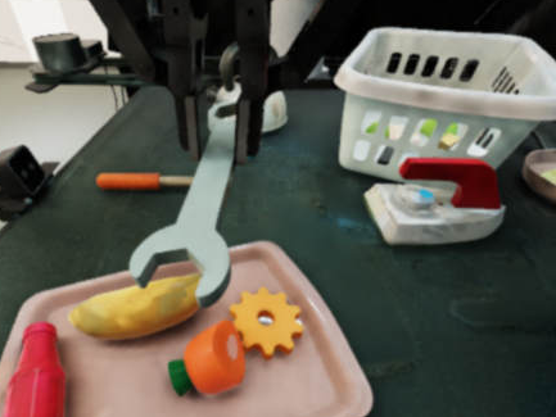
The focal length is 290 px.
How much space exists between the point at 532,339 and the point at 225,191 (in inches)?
9.78

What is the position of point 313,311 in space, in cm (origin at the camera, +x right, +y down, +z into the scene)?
(2.2, 7.6, 22.1)

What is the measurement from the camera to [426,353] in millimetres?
225

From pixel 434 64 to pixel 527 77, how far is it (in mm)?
509

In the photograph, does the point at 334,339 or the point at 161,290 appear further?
the point at 334,339

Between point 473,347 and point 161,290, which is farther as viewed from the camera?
point 473,347

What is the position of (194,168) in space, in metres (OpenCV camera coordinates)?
(-0.117, -0.052, 0.382)

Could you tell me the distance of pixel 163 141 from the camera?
43.3 centimetres

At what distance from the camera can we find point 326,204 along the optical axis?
13.79 inches

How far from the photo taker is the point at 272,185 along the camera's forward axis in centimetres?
37.0

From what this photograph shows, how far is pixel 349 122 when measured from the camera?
0.366 m

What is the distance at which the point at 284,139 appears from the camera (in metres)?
0.473

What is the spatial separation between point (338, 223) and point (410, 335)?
0.124 metres

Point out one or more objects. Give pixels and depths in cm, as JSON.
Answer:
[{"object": "wrench", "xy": [204, 199], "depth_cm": 14.5}, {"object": "white basket", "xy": [383, 95], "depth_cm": 32.1}, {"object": "yellow gear", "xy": [278, 306], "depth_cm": 22.0}, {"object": "red toy", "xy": [34, 379], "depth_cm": 13.2}, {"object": "orange toy", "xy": [220, 370], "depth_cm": 15.4}, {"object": "yellow toy", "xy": [90, 320], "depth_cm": 16.5}]

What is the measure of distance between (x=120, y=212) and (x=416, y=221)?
0.297m

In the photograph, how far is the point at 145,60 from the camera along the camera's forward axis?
13.7cm

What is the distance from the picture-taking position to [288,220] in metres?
0.321

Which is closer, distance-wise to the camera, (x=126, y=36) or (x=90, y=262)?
(x=126, y=36)
